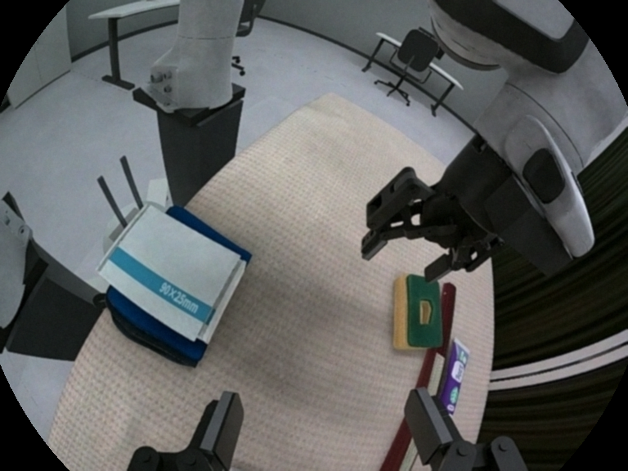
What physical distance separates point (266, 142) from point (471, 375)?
1.858ft

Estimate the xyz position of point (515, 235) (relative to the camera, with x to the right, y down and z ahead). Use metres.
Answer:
(0.105, 0.000, 0.090)

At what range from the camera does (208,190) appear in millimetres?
307

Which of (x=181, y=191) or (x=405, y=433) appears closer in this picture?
(x=405, y=433)

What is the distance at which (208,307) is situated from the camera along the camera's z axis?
19.1cm

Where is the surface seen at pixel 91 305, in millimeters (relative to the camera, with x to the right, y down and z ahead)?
(-402, 127, 274)

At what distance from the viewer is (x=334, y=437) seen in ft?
0.66

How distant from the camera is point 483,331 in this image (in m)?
0.36

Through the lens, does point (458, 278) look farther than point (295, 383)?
Yes

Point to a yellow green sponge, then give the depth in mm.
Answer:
[423, 333], 274 mm

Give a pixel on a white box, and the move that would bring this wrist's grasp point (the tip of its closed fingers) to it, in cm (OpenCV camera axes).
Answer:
(188,304), offset (-11.9, -2.1, 8.5)

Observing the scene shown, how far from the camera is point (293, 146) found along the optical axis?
0.41 metres

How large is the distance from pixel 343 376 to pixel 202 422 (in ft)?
0.70

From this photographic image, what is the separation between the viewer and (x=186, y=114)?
33.9cm

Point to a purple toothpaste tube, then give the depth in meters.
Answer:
(453,380), 0.260 meters

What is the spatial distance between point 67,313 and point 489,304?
31.88 inches

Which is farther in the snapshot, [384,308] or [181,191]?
[181,191]

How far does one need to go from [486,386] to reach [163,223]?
581mm

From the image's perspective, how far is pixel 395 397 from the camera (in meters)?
0.25

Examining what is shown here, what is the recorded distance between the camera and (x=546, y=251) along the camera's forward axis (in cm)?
9.3
